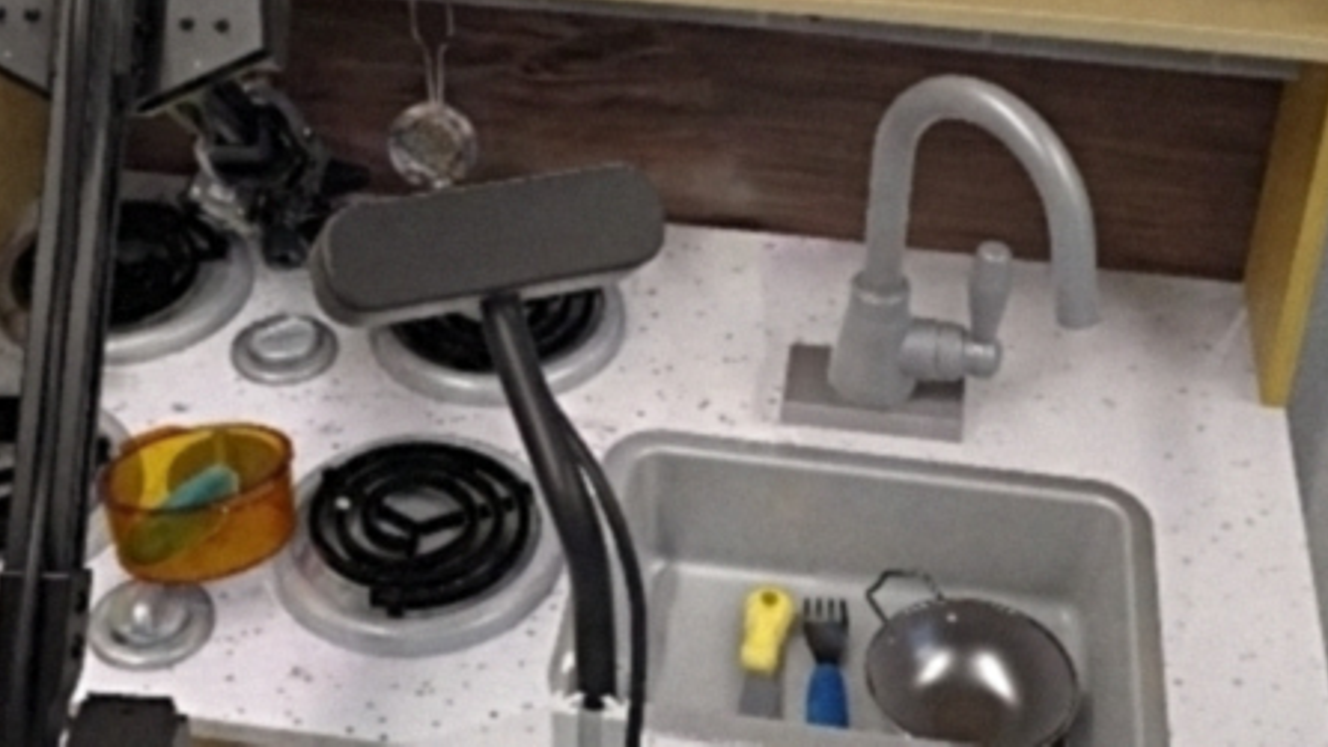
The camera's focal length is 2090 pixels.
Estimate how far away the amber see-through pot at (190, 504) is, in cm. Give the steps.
True size ≈ 8.1 cm
Edges: (104, 509), (294, 499)
Size in pixels = √((294 − 104)² + (509 − 499)²) = 190 px
Depth = focal length × true size / size in pixels = 2090 × 8.1 / 190 = 89.1 cm
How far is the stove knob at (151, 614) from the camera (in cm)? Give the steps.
True size ≈ 3.8 cm
Edges: (104, 614), (192, 614)
Size in pixels = 192 − 104 = 88 px
Depth = focal length × true size / size in pixels = 2090 × 3.8 / 88 = 90.2 cm
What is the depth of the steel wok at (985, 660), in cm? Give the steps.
True size ≈ 9.4 cm
Edges: (866, 655), (1074, 664)
Size in pixels = √((1074 − 866)² + (664 − 655)²) = 208 px
Depth = focal length × true size / size in pixels = 2090 × 9.4 / 208 = 94.5 cm
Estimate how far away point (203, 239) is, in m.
1.130
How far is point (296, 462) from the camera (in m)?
1.001
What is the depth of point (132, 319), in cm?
107.0
